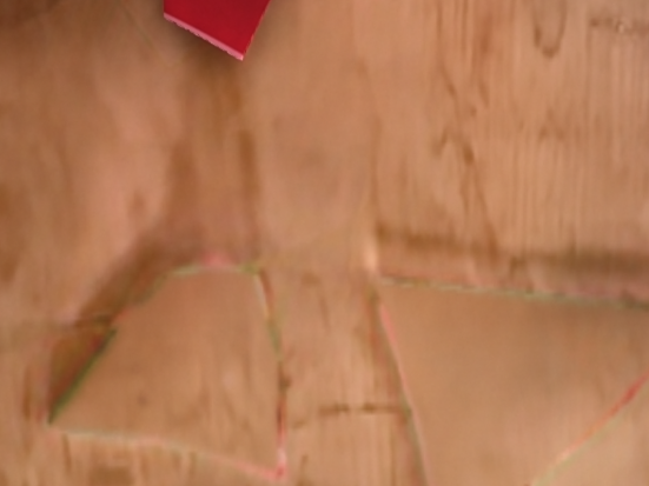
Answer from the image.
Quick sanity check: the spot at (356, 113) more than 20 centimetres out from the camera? No.
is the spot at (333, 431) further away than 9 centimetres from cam Yes.
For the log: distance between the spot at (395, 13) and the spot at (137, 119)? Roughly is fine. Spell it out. Seven centimetres.
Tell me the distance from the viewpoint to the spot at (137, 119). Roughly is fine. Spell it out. Thirteen centimetres.
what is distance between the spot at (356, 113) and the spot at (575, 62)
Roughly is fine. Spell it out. Five centimetres.
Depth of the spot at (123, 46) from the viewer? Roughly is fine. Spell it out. Thirteen centimetres.
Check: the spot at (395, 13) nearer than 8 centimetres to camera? No.
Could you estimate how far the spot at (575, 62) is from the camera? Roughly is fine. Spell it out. Thirteen centimetres.
